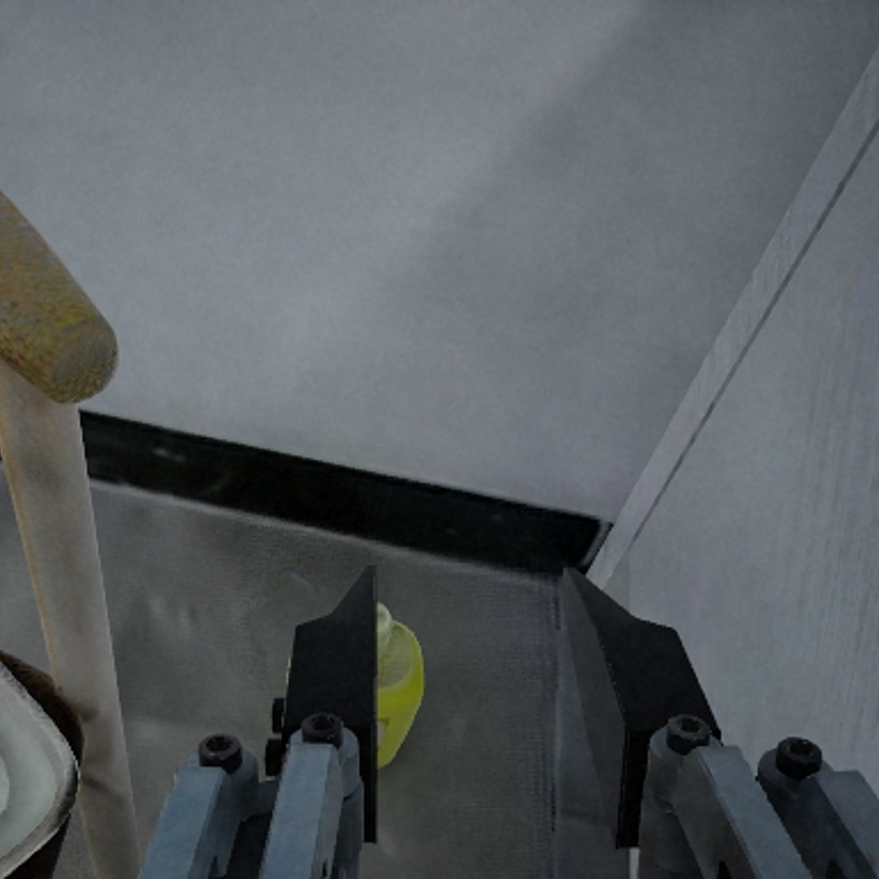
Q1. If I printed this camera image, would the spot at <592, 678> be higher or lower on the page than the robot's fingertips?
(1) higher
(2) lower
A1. 2

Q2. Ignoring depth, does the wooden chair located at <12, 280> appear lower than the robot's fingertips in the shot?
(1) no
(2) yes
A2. 1

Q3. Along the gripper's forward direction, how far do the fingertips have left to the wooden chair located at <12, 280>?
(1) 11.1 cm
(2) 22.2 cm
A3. 1

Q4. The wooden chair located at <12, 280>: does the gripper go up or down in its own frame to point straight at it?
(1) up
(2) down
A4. 1

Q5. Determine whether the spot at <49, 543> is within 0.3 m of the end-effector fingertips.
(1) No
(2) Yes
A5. 2

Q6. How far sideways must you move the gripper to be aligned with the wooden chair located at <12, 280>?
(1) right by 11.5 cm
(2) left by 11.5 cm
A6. 2

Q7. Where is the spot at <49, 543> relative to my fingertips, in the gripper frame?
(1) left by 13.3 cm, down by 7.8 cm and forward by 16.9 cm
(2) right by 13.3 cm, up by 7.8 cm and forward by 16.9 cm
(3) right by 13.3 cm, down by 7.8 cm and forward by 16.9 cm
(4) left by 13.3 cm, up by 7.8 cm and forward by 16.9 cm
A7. 1

